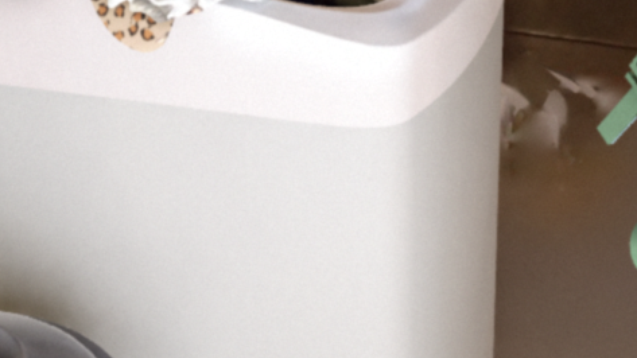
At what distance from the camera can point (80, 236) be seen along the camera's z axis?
286.6 centimetres

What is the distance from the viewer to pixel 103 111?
274.0 cm

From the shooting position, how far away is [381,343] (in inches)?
111.79

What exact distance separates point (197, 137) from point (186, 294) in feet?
0.862

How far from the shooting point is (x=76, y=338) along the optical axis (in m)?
2.763

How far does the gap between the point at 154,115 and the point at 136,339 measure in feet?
1.269

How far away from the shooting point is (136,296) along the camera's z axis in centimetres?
289.8

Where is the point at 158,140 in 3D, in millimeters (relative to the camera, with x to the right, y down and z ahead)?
(-214, -51, 2742)

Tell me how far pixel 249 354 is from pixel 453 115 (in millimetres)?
453

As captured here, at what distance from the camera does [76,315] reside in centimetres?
294.7

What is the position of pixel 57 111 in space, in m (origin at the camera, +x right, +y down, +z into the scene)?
(-0.351, -0.091, 2.760)

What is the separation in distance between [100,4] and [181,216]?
391 mm

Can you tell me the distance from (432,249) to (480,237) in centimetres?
21.8

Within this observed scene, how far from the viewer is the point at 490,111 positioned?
9.766 feet

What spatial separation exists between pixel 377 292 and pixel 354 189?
0.558ft

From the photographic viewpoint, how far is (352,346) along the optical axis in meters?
2.846

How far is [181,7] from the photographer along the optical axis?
2.516m

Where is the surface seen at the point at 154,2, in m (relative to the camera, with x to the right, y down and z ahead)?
(-0.200, -0.216, 2.509)
